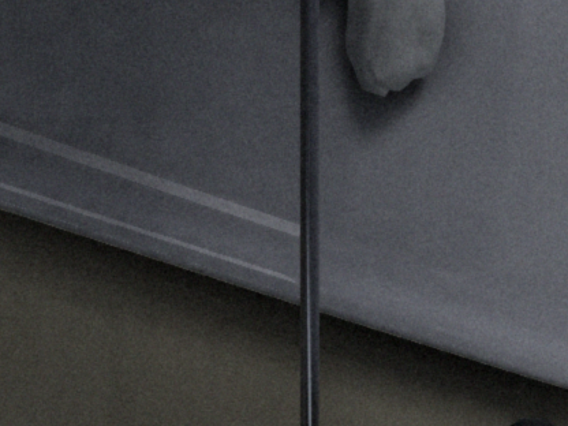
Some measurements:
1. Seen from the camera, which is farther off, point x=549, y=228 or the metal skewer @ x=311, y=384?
The farther one is point x=549, y=228.
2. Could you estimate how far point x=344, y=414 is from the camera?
Close to 0.199 meters.
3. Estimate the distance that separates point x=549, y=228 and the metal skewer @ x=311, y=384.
Just about 0.105 meters.
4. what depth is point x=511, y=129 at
Roughly 0.204 meters from the viewpoint.
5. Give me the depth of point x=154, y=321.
The depth is 0.195 meters.
